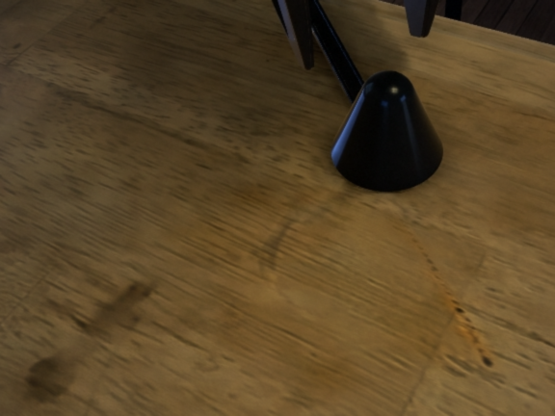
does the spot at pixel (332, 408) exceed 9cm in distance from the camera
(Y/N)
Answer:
Y.
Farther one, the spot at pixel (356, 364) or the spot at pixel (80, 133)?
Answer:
The spot at pixel (80, 133) is farther.
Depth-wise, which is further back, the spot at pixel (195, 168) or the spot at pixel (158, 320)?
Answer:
The spot at pixel (195, 168).
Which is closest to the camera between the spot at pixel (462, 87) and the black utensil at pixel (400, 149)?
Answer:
Closer: the black utensil at pixel (400, 149)
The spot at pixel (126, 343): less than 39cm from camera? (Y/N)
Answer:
Y.
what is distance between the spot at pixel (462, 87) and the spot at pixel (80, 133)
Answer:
About 13.7cm.
